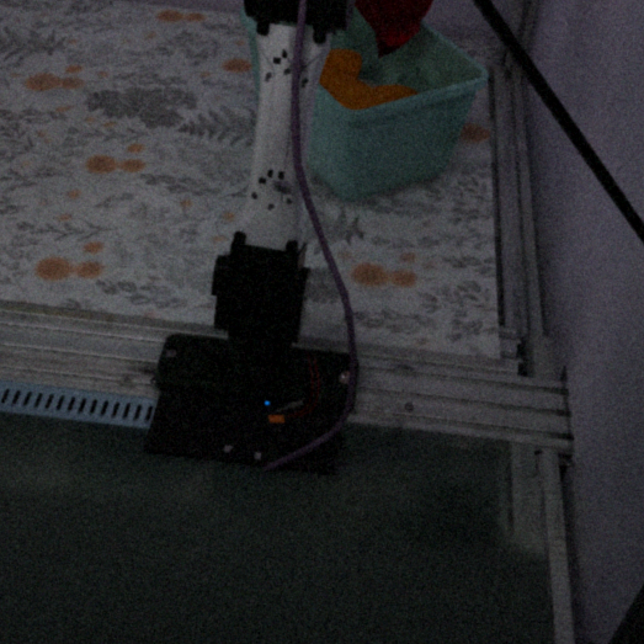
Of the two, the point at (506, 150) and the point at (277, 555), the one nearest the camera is the point at (277, 555).
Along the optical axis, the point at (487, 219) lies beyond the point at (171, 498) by 32.8cm.
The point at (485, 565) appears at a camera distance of 83.0cm.
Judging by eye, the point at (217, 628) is 77.1cm from the camera.
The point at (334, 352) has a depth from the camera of 103.5cm.
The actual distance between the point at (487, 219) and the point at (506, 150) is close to 21.9cm.
